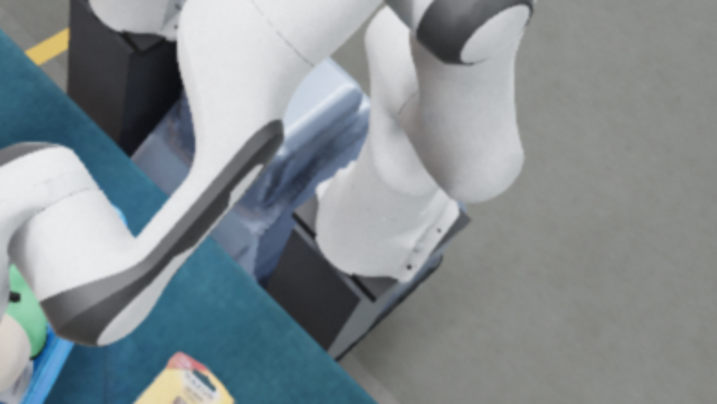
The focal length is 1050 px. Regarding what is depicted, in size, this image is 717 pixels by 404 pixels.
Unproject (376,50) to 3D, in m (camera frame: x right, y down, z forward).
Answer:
(0.020, -0.171, 1.200)

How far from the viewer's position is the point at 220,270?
140.7cm

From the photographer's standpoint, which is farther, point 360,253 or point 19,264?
point 360,253

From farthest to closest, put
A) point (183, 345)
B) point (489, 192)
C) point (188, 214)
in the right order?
point (183, 345) > point (489, 192) > point (188, 214)

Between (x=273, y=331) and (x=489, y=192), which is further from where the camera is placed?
(x=273, y=331)

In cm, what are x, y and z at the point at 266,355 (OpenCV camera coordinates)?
(-12.1, 20.0, 136.4)

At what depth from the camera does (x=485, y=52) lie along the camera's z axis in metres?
0.862

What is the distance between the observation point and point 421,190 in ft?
4.209

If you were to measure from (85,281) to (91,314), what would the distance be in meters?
0.027

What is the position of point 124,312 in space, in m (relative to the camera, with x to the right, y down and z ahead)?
(-0.191, 0.090, 0.843)

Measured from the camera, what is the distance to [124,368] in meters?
1.305

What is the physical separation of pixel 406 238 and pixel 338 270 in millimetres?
123

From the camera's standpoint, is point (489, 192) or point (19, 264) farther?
point (489, 192)

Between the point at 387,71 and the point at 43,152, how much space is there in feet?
1.478

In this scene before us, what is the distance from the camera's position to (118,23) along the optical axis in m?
1.532

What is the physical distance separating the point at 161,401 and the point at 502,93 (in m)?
0.568

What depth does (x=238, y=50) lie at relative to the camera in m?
0.796

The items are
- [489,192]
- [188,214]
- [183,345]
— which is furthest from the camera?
[183,345]

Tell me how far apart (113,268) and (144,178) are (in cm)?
62.4

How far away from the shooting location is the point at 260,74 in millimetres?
805

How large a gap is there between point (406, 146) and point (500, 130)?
0.171 meters

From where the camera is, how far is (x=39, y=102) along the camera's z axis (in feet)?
4.790

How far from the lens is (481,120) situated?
1.108m
